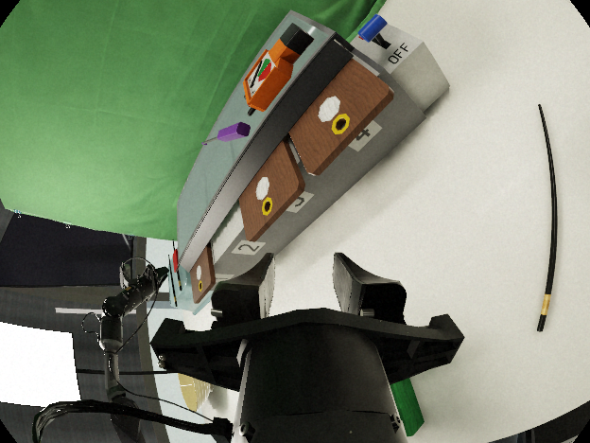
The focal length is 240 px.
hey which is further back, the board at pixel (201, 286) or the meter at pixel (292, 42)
the board
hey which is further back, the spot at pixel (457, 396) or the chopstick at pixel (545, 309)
the spot at pixel (457, 396)
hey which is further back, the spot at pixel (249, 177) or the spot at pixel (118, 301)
the spot at pixel (118, 301)
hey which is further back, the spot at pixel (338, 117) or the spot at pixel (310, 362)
the spot at pixel (338, 117)
